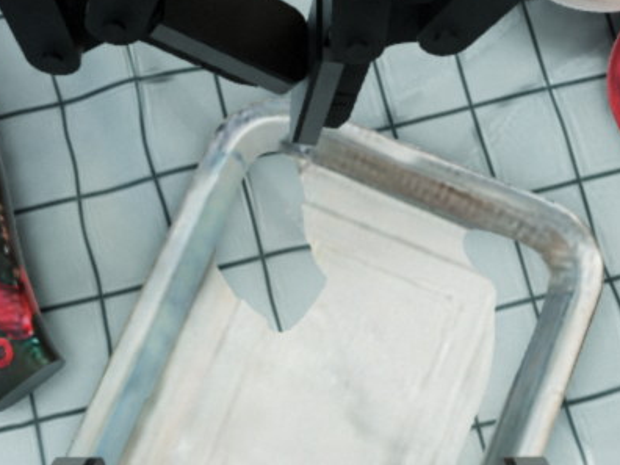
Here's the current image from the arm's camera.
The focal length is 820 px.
The camera is separated from the spot at (97, 265) by 0.372 metres.
The estimated depth of the spot at (459, 216) from the camera is 0.367 metres.
In the real scene, the spot at (318, 456) and the spot at (578, 378) are separated by 0.117 metres, point to point.
The scene depth at the spot at (365, 434) is 0.350 metres.
In the real scene, the spot at (97, 265) and the spot at (365, 434) are separated by 0.141 metres, point to point.
From the viewpoint of this photo, the spot at (190, 91) is 0.382 metres away.
